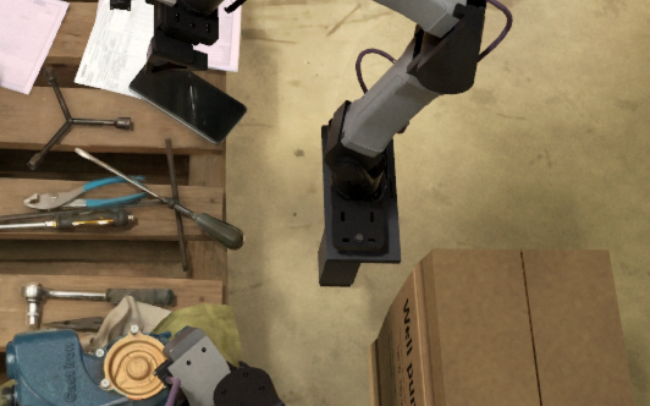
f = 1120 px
A straight line from the blue handled slip joint pliers @ (49,199) to the black smartphone @ (208,121) would be 0.25m long.
The picture puts the black smartphone @ (208,121) at a depth of 1.61m.
Seen from the camera, pixel (11,67) lies further off than pixel (18,387) by about 0.39m.
In this image, the depth of the blue handled slip joint pliers @ (49,199) is roughly 1.53m.
Pixel (103,338) lies at roughly 1.42m from the camera.
Pixel (569,283) lies at roughly 1.45m from the camera.
The z-distance from the camera to pixel (451,251) is 1.45m.
Seen from the camera, pixel (122,308) lies at a depth of 1.45m.
